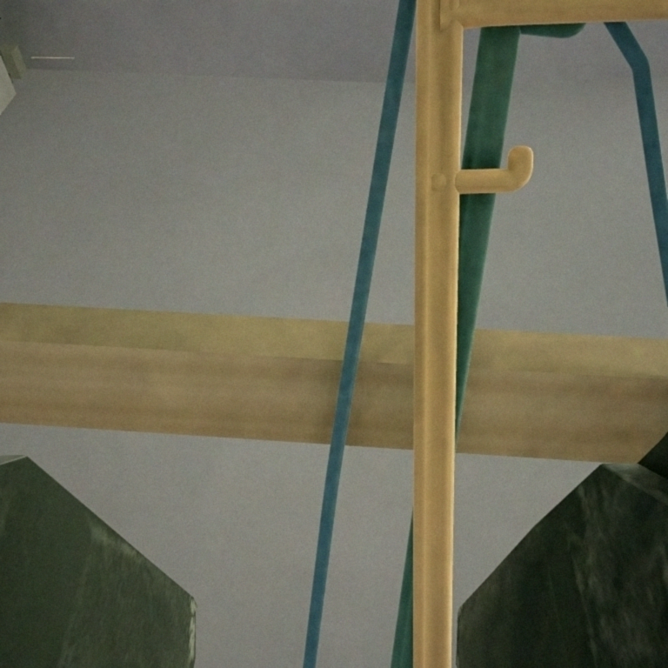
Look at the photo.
The distance from the blue hanger located at 396,96 to the light orange hanger located at 428,619 is 12.1 cm.
The distance from the spot at pixel 69,349 to the spot at pixel 86,405 is 2.4 cm.
The distance from the spot at pixel 302,342 to the spot at pixel 247,330 is 1.8 cm.
The distance from the spot at pixel 444,146 to the spot at pixel 427,664 is 11.5 cm.
The blue hanger located at 396,96 has a depth from the camera of 15.1 cm.
